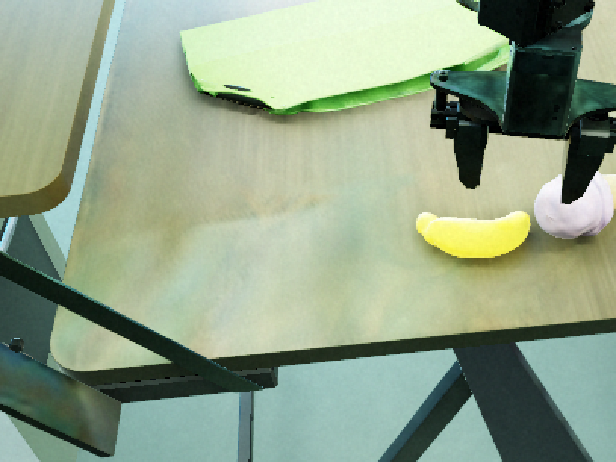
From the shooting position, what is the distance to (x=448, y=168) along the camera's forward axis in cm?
57.8

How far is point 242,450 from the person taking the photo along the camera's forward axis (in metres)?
1.132

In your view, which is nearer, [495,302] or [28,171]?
[28,171]

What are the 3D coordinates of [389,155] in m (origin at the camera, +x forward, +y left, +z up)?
(0.595, -0.055, 0.051)

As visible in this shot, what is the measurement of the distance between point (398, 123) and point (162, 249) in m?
0.185

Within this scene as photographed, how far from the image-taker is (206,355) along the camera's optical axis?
49.9cm

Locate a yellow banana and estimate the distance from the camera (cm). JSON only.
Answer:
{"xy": [442, 234], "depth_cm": 51.5}

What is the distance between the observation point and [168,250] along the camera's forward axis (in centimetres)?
56.0

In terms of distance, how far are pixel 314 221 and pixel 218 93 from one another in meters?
0.145

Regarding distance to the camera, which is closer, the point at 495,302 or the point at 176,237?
the point at 495,302

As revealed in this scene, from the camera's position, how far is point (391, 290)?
1.682 feet

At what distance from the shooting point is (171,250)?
1.835 feet

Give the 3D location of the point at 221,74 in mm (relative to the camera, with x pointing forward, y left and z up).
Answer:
(653, 62, 113)

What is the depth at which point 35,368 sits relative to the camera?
486 mm

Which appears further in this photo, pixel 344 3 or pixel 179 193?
pixel 344 3

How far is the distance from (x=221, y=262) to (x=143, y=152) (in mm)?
128

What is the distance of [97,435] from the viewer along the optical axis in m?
0.495

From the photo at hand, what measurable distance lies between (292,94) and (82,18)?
16.0 cm
